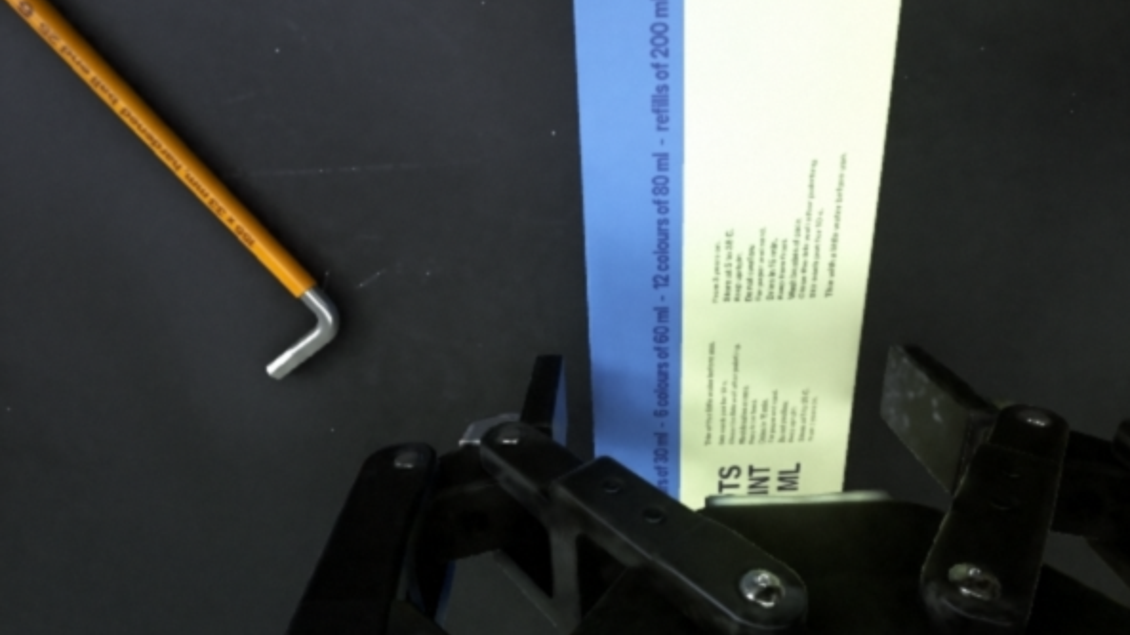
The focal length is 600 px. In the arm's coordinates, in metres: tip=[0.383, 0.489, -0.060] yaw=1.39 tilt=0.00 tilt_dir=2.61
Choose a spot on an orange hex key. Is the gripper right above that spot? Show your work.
Orange hex key: pixel (138, 115)
Going straight down, the gripper lands at: (699, 324)
Gap right in the picture ≈ -0.162 m
Gap up in the picture ≈ 0.073 m
Picture right, in the arm's axes = (cos(yaw), sin(yaw)) = (cos(1.39), sin(1.39)) = (0.180, 0.984)
Picture up, in the arm's axes = (-sin(yaw), cos(yaw)) = (-0.984, 0.180)
Move = gap right × picture right + gap up × picture up = -0.162 × (0.180, 0.984) + 0.073 × (-0.984, 0.180) = (-0.101, -0.146) m
New position = tip + move = (0.383, 0.489) + (-0.101, -0.146) = (0.282, 0.343) m
Length of the move = √((-0.101)² + (-0.146)²) = 0.178 m
Lined up (within 0.02 m)? 0.178 ≥ 0.02, so no
